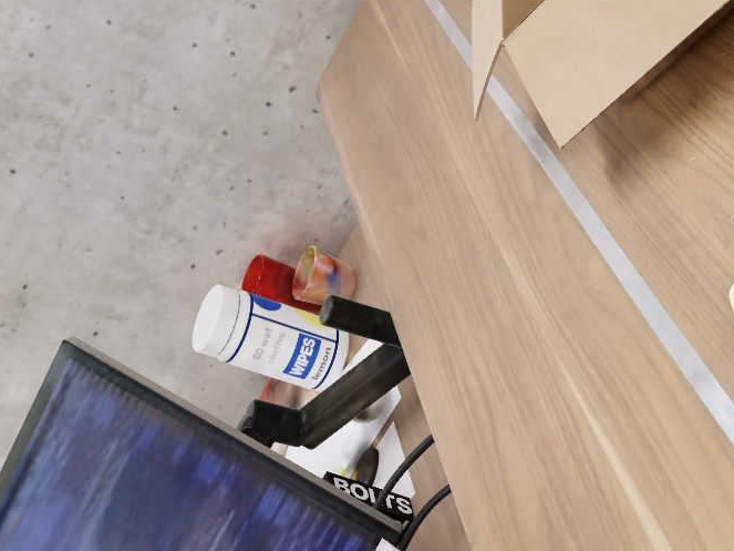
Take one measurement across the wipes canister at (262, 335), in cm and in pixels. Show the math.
Actual span ≈ 22.8 cm
Endpoints: (198, 314), (345, 363)
Span in the image = sqrt((345 - 198)^2 + (363 - 314)^2) = 155 px
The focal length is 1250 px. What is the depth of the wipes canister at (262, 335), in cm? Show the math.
Distance = focal length * actual span / span in the image = 1250 * 22.8 / 155 = 183.9 cm
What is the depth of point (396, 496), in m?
1.522
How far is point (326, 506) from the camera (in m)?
1.200
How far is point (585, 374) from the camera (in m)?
0.997
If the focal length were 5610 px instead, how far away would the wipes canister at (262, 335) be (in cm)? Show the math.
Distance = focal length * actual span / span in the image = 5610 * 22.8 / 155 = 825.2 cm
